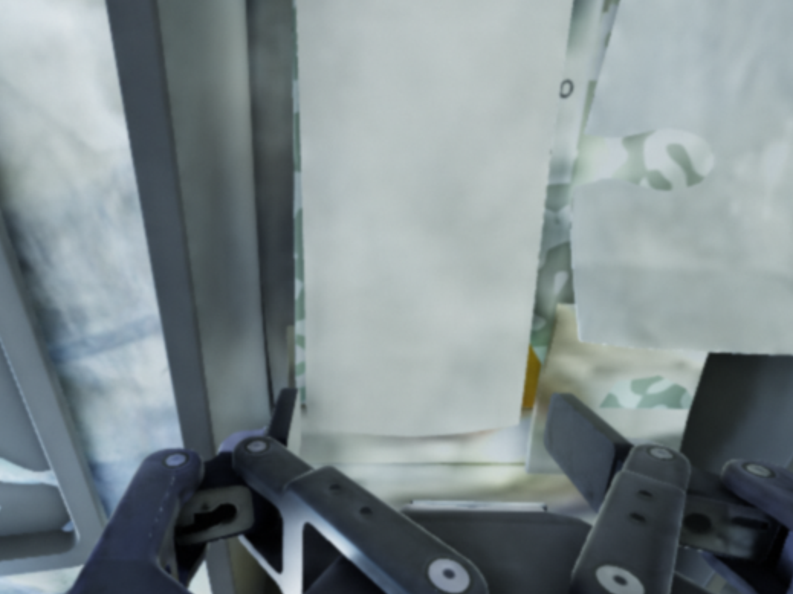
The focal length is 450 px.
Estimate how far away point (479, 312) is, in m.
0.163
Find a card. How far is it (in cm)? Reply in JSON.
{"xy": [440, 301], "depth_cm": 16.1}
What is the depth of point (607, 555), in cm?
7.1
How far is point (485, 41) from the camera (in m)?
0.136
